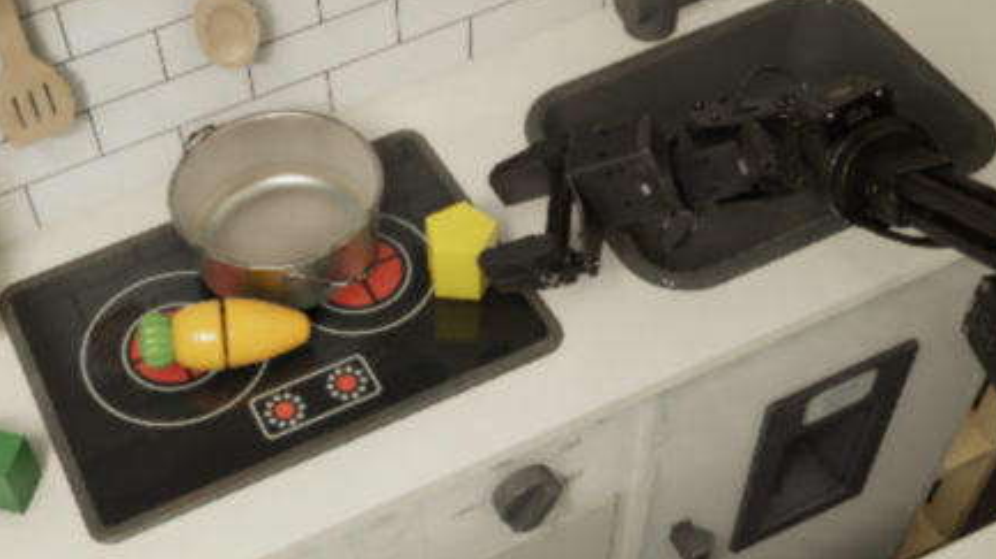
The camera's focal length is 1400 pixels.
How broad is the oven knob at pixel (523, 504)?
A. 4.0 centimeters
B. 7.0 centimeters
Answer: A.
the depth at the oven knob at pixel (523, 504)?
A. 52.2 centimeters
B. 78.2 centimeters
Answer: B.
